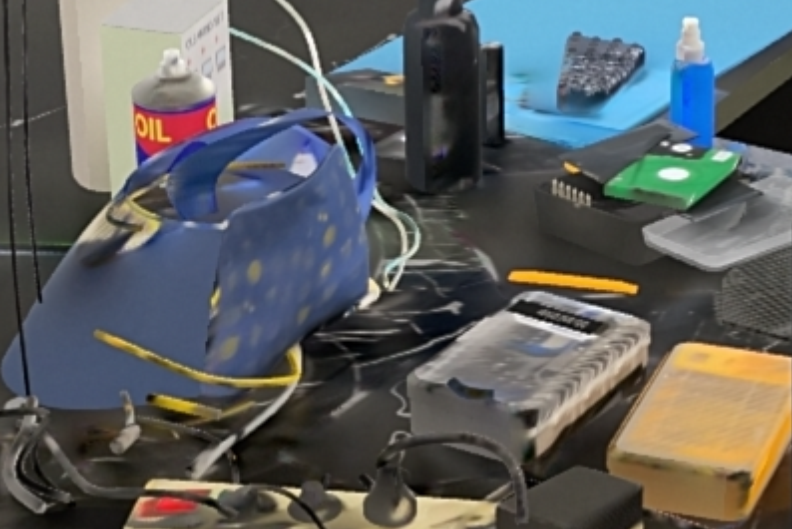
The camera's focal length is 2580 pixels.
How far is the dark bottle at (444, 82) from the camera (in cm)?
211.7
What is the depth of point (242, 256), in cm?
181.3
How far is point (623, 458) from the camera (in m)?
1.68
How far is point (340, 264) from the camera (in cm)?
191.7
